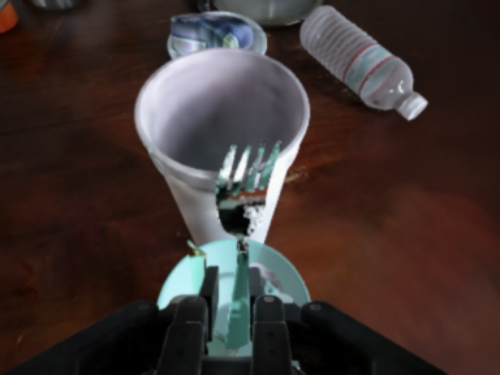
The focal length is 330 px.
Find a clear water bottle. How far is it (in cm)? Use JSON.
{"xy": [393, 87], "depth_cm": 39.5}
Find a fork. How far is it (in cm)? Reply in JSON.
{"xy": [235, 215], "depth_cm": 17.0}
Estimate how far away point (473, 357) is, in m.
0.297
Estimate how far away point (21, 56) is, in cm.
48.8
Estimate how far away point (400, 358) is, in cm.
10.2
